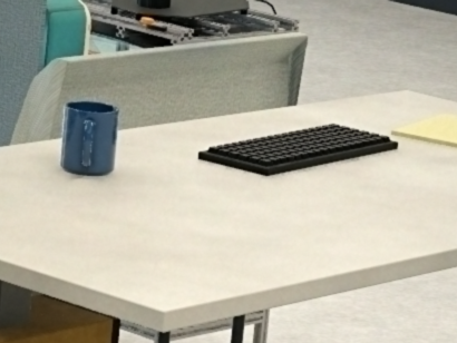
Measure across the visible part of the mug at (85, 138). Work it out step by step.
Actual size: about 7.9 cm
Edges: (62, 136), (116, 141)
Size in pixels = sqrt((116 - 62)^2 + (141 - 136)^2) = 54 px
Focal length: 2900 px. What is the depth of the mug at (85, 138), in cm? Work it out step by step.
Distance from the camera = focal length * actual size / size in pixels = 2900 * 7.9 / 54 = 424.3 cm
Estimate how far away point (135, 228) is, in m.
3.911
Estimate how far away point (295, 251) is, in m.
3.879
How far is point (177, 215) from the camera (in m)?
4.011
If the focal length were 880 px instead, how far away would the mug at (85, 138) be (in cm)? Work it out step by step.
Distance from the camera = focal length * actual size / size in pixels = 880 * 7.9 / 54 = 128.7 cm
